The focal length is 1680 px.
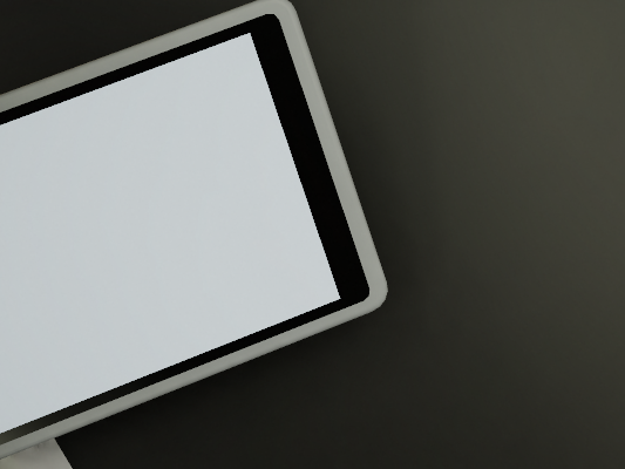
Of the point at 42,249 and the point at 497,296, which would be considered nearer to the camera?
the point at 42,249

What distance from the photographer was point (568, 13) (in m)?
0.950

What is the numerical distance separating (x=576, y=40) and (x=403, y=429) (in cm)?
24.0

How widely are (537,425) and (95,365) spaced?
0.245 m

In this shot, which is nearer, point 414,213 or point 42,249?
point 42,249

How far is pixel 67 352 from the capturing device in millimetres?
853

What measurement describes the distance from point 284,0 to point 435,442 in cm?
25.4

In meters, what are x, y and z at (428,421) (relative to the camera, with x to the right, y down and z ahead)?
(0.063, 0.102, 0.917)

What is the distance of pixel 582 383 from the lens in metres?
0.925

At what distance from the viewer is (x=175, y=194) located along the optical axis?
853mm

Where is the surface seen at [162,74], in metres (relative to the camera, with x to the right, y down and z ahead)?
(-0.075, -0.080, 0.844)

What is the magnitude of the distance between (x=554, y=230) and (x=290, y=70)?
184mm

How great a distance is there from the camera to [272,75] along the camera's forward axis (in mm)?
855

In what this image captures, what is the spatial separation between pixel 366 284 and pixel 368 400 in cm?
7.5

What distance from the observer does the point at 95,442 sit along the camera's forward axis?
0.903 metres

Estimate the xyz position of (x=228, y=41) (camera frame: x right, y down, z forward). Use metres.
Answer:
(-0.043, -0.097, 0.848)

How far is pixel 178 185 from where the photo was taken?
0.852 m

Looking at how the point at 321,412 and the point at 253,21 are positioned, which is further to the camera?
the point at 321,412

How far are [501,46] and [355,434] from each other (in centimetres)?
23.2

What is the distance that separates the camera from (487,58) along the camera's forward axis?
94.4cm

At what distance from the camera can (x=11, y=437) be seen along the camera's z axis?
2.802 ft
